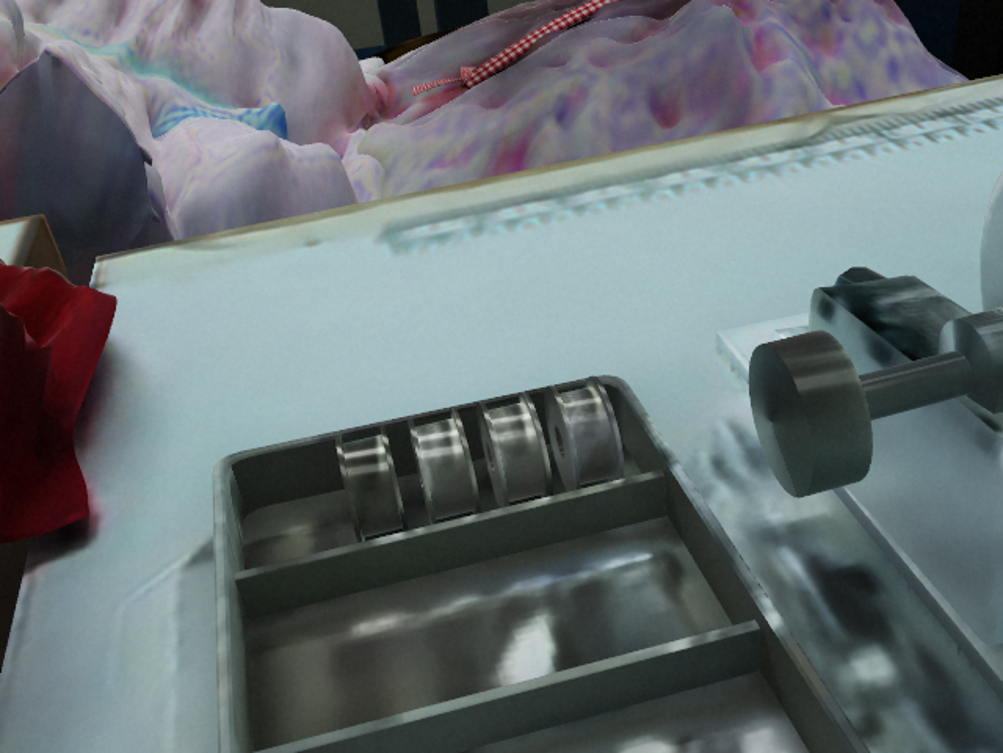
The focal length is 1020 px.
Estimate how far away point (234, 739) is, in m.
0.139
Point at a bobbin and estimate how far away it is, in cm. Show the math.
Position in the image: (434, 440)
Edges: (434, 422), (455, 514)
Span in the image = √((455 - 434)² + (514 - 422)²) = 94 px
True span ≈ 1.7 cm
Distance = focal length × true span / span in the image = 1020 × 1.7 / 94 = 18.4 cm
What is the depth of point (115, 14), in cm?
52.6
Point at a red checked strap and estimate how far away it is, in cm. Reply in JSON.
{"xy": [503, 57], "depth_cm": 60.0}
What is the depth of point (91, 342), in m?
0.238
